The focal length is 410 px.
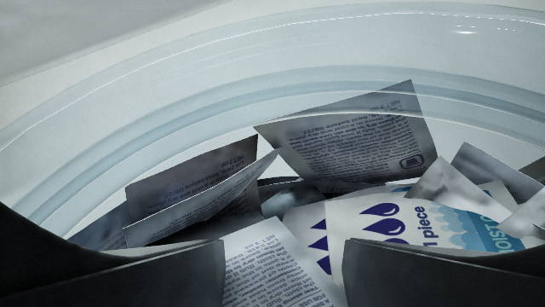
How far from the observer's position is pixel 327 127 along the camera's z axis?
133mm

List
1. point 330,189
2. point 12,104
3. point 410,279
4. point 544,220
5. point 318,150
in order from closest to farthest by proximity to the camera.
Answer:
point 410,279 < point 544,220 < point 318,150 < point 330,189 < point 12,104

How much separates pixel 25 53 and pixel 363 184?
0.430 meters

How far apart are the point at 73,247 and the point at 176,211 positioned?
89 millimetres

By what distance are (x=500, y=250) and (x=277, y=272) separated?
2.45 inches

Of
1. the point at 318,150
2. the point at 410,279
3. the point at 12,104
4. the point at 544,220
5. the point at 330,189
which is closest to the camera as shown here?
the point at 410,279

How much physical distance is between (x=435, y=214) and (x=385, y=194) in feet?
0.064

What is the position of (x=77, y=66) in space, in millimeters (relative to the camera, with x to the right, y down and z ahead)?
(-219, -98, 465)

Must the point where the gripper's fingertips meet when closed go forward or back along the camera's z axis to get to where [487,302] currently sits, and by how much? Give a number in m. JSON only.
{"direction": "back", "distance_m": 0.070}

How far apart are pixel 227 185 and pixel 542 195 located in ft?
0.302

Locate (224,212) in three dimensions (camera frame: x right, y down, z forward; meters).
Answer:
(-0.017, 0.021, 0.148)

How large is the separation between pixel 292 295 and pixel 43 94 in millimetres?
430

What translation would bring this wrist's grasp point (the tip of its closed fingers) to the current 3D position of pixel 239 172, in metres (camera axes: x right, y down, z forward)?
(-0.013, -0.021, 0.020)

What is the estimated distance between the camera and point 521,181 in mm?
132

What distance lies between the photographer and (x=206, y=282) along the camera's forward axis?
84mm

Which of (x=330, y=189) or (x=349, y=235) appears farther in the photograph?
(x=330, y=189)

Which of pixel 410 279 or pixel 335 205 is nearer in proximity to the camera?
pixel 410 279

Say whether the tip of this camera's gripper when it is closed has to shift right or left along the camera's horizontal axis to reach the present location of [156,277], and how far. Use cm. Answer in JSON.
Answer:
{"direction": "left", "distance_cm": 1.7}

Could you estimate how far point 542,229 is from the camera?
0.369 feet

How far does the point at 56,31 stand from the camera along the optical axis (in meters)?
0.443

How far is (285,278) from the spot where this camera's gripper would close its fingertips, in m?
0.009

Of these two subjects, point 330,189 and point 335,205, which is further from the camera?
point 330,189

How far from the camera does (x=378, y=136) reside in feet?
0.444

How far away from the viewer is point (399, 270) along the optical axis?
6.6cm

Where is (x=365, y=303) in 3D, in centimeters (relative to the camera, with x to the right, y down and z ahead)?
(2.0, 3.1, 8.7)

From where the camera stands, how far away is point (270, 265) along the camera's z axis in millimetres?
119

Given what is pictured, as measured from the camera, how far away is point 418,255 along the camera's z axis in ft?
0.191
